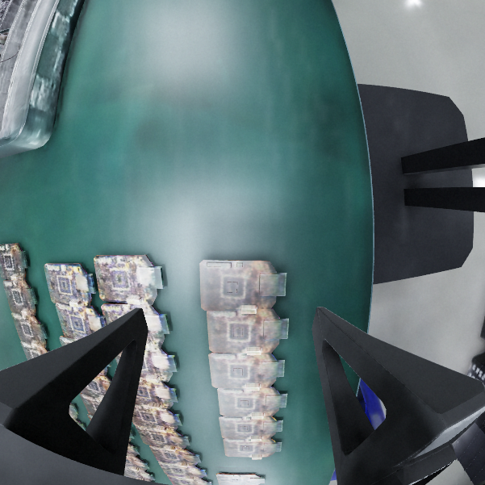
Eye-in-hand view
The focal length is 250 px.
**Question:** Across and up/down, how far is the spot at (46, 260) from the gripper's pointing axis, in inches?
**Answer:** The alignment correction needed for the spot at (46, 260) in gripper coordinates is 7.0 inches to the left and 1.0 inches down.

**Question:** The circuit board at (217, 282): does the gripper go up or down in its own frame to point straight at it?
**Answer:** In the gripper's own frame, the vertical direction toward the circuit board at (217, 282) is down.

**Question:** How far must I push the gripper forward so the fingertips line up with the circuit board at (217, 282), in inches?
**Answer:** Around 2.7 inches to go.

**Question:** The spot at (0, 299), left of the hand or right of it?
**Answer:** For the spot at (0, 299), it's left.

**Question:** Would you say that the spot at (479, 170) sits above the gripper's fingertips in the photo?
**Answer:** Yes.

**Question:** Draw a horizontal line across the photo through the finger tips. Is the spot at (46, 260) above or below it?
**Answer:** In the photo, the spot at (46, 260) is above the finger tips.

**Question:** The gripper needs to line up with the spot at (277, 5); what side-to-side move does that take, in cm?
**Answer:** Something like 3.9 centimetres to the right.

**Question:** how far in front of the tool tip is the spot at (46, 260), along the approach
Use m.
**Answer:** Close to 0.089 metres.

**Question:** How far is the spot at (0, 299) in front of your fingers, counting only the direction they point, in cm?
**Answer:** The spot at (0, 299): 8.1 centimetres.

